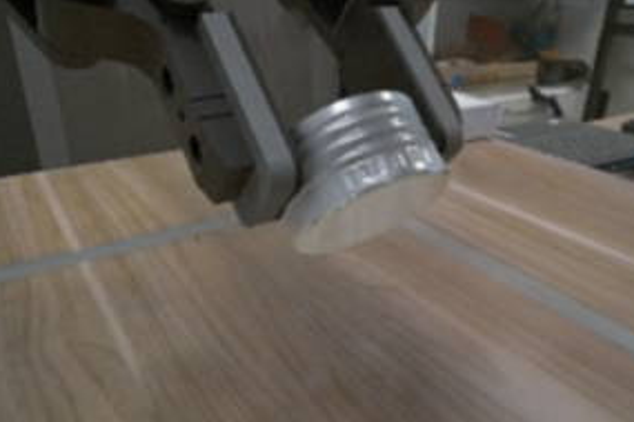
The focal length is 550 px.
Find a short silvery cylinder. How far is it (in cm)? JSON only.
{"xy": [354, 181], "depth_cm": 9.7}
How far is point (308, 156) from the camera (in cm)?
10.1
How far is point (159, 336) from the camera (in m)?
0.318
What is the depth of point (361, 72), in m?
0.133
